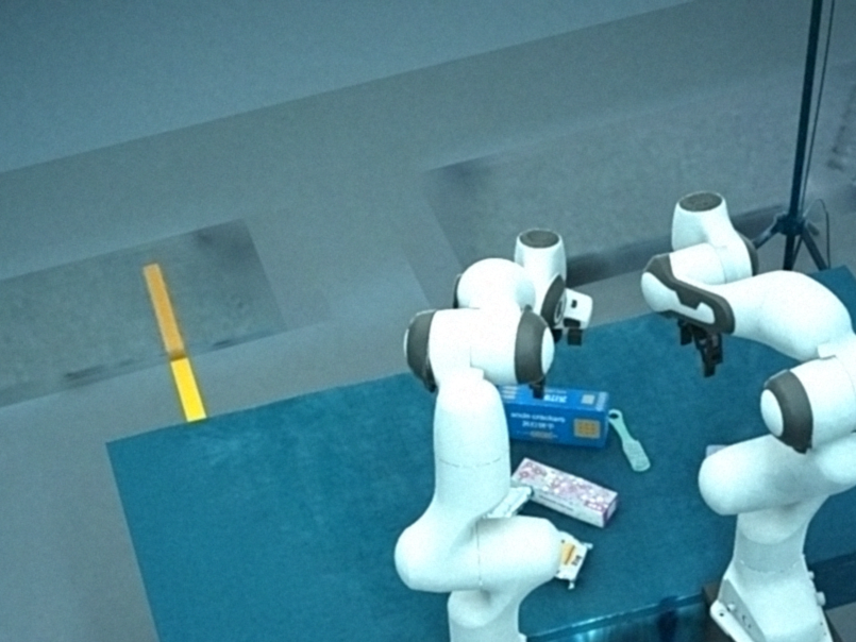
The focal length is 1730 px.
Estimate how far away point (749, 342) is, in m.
3.404
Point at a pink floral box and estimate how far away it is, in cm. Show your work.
Position in the image: (588, 507)
Opposite edges: (514, 472), (613, 512)
Apparent size = sqrt((613 - 514)^2 + (512 - 472)^2) = 107 px
Physical size: about 19.5 cm
Distance from the camera = focal length * physical size / apparent size = 1730 * 19.5 / 107 = 315.3 cm
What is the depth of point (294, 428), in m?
3.351
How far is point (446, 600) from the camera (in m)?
3.045
